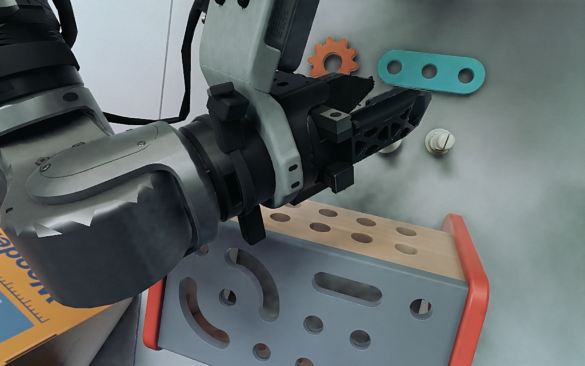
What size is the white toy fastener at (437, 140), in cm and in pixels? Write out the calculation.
Real size: about 2.8 cm
Edge pixels: (429, 132), (448, 151)
Apparent size = sqrt((448 - 429)^2 + (151 - 132)^2) = 27 px
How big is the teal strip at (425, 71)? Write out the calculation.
Real size: about 10.5 cm
Edge pixels: (377, 66), (484, 78)
Apparent size = sqrt((484 - 377)^2 + (78 - 66)^2) = 108 px
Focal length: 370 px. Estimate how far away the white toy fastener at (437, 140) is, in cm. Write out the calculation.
Depth = focal length * real size / apparent size = 370 * 2.8 / 27 = 38.4 cm
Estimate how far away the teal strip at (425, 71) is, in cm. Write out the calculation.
Depth = focal length * real size / apparent size = 370 * 10.5 / 108 = 36.0 cm
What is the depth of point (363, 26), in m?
0.391
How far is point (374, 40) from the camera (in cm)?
38.9
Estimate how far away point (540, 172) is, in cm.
36.2
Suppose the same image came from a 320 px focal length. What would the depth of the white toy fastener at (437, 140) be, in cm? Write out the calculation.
Depth = focal length * real size / apparent size = 320 * 2.8 / 27 = 33.2 cm
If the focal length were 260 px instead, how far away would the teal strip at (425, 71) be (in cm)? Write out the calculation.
Depth = focal length * real size / apparent size = 260 * 10.5 / 108 = 25.3 cm
